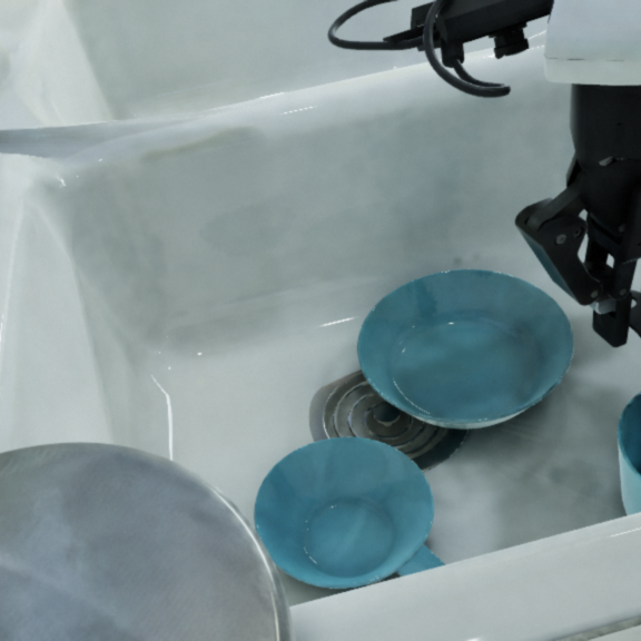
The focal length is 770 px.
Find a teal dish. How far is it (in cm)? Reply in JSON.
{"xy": [472, 345], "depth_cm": 55.8}
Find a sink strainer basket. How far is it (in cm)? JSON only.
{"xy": [386, 411], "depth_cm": 52.7}
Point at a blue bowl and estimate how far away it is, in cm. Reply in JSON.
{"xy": [312, 529], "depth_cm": 46.0}
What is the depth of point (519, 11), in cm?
37.4
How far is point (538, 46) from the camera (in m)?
0.551
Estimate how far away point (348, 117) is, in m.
0.533
